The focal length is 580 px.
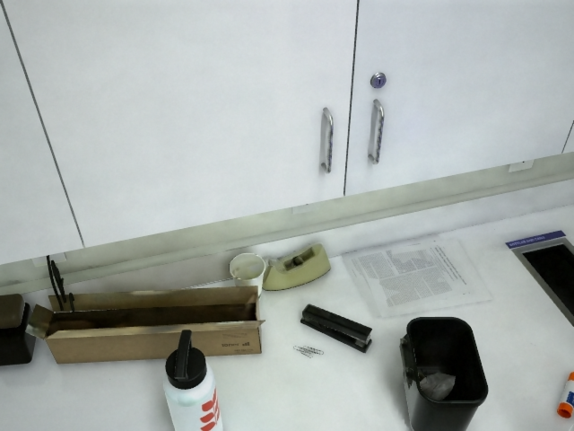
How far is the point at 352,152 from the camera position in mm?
932

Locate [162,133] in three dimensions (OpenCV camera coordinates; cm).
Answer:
(-17.4, -11.5, 81.3)

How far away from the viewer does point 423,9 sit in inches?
31.59

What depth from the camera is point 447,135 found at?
38.05 inches

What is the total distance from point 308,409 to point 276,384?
0.087 meters

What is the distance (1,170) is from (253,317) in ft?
2.238

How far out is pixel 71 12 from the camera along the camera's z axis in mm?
676

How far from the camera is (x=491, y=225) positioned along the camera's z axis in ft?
5.276

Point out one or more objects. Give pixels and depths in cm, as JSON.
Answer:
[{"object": "brown cardboard box", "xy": [112, 333], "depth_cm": 120.9}, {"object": "white water bottle", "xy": [198, 404], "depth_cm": 101.1}, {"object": "printed sheet", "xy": [380, 292], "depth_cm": 143.0}, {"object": "beige tape dispenser", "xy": [305, 274], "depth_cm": 143.8}, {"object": "white paper sheet", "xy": [447, 268], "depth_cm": 148.6}]

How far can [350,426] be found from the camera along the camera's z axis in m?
1.171

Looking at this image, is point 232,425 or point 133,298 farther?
point 133,298

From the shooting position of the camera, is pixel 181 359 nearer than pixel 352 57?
No

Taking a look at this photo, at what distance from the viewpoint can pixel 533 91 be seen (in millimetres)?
957

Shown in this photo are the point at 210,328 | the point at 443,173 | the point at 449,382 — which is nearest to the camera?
the point at 443,173

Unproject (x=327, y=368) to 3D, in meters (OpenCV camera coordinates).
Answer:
(0.089, 0.334, 1.271)

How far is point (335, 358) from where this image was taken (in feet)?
4.233

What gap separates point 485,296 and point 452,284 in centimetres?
8.3

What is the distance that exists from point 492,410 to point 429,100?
67.7cm
